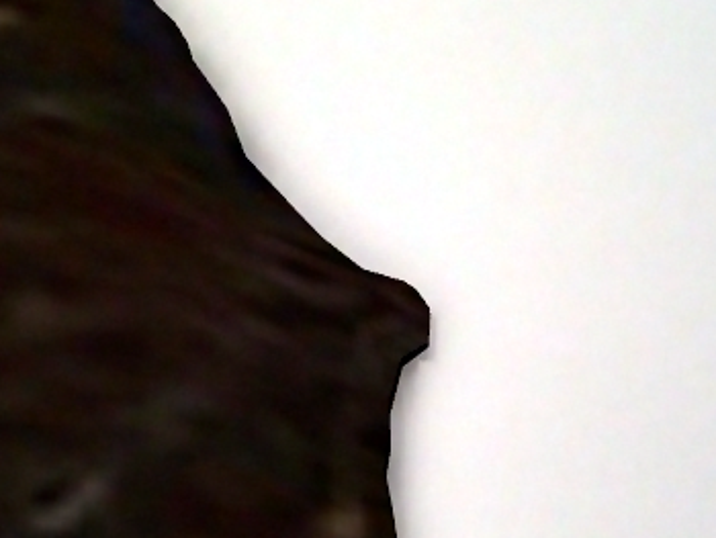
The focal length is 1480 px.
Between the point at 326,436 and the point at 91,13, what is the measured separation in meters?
0.07

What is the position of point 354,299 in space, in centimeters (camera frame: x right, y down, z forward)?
(0.0, 0.4, 20.0)

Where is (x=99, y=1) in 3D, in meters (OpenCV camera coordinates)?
(-0.038, -0.039, 0.216)

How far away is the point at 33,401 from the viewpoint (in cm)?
18.9

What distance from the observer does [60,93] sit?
0.20 metres

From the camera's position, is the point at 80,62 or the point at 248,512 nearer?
the point at 248,512

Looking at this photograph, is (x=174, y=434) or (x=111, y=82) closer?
(x=174, y=434)

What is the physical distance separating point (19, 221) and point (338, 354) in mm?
46

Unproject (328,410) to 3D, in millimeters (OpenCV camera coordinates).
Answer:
(-4, 18, 191)

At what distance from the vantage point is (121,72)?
207 millimetres

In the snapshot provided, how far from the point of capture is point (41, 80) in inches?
8.00

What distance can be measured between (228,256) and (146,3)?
0.157 ft

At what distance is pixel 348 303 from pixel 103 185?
0.119 feet

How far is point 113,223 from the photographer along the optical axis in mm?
194

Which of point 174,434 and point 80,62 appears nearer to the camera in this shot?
point 174,434

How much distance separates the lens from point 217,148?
207 mm

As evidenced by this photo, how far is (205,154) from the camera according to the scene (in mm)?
205

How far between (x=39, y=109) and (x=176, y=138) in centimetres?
1.9

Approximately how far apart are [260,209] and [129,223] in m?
0.02

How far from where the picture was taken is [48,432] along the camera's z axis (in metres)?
0.19

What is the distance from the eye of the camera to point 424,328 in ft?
0.66
